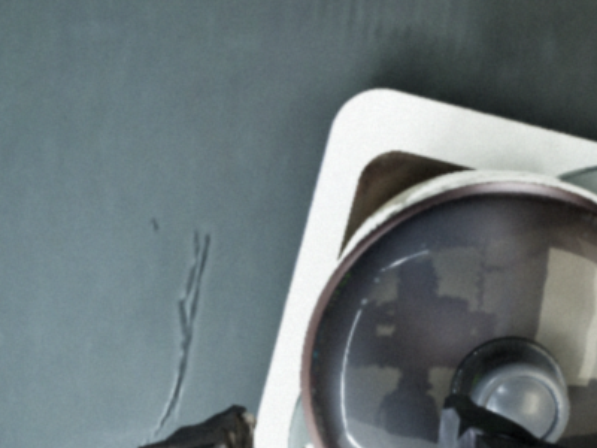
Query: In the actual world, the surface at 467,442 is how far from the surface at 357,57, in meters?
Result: approx. 0.199m
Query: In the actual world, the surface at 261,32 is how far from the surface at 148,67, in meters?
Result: approx. 0.047m
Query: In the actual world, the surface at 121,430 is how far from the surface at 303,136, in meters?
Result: approx. 0.146m
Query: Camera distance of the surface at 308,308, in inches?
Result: approx. 12.2in
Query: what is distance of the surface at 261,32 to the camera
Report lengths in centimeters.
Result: approx. 32.8cm
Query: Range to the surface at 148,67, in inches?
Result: approx. 13.1in
